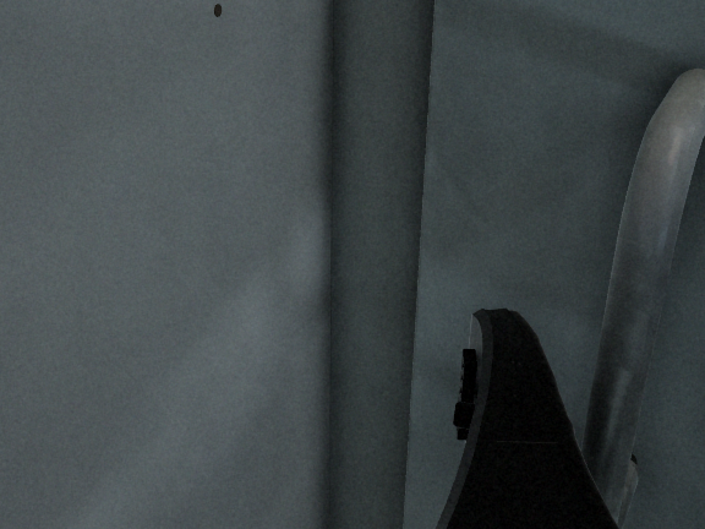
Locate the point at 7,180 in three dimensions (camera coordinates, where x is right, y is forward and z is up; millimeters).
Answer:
(-36, 89, 9)

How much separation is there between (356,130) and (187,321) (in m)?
0.048

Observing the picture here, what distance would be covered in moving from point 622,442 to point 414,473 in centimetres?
6.7

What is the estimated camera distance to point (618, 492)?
0.364ft

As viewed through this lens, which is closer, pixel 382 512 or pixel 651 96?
pixel 651 96

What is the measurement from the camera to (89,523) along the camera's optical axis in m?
0.116

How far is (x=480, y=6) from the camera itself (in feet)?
0.405

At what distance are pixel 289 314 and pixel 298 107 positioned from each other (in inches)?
1.51

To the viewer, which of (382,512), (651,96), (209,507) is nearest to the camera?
(651,96)

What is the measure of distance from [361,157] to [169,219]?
4.8 centimetres

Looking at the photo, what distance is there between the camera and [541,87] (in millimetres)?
125

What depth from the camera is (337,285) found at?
0.556 feet

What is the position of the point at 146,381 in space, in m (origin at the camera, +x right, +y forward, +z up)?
(-0.029, 0.120, -0.016)

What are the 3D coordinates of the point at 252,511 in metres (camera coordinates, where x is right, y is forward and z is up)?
(-0.019, 0.162, -0.046)

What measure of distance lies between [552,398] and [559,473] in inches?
0.51

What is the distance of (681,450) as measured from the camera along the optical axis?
0.139 m

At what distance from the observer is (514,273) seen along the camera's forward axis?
0.139 m

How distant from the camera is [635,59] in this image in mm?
117

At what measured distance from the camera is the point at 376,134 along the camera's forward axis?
0.495 ft

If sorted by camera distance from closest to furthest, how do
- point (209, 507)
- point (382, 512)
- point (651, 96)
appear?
point (651, 96)
point (209, 507)
point (382, 512)

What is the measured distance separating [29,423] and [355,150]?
7.7 centimetres

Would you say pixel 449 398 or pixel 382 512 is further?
pixel 382 512
